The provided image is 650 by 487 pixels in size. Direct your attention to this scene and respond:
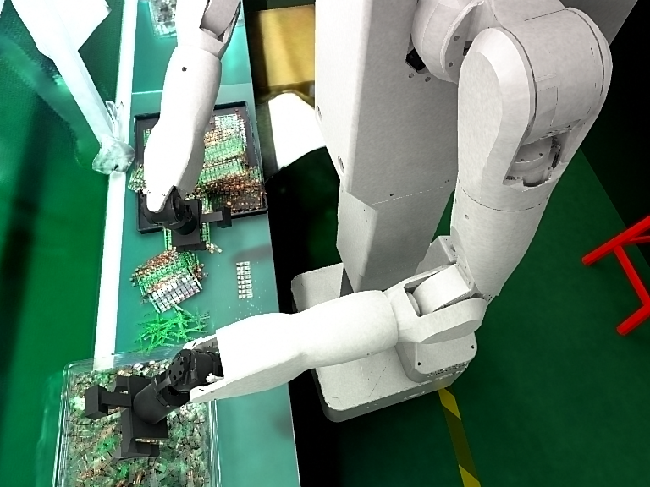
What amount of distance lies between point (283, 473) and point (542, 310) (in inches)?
55.59

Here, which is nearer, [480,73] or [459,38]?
[480,73]

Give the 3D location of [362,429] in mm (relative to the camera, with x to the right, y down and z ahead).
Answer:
(133, 656, 1677)

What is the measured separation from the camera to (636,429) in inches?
66.91

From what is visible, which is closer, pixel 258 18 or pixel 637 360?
pixel 637 360

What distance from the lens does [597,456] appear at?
5.408ft

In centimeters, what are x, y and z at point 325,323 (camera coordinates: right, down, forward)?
(0.1, 12.3, 73.3)

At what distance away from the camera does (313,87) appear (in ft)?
6.46

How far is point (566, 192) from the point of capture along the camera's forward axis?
7.374 ft

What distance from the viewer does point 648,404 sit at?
174.5cm

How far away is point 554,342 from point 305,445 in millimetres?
1040

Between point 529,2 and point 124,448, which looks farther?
point 124,448

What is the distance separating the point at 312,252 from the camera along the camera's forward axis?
2.04m

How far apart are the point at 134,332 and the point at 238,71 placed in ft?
2.88

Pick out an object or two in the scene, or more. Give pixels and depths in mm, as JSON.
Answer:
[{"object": "circuit board panel", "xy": [209, 147], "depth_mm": 1283}, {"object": "clear plastic tray", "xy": [59, 479], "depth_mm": 867}]

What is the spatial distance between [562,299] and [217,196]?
4.927 feet

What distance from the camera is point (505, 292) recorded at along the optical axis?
1.97m

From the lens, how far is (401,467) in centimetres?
161.5
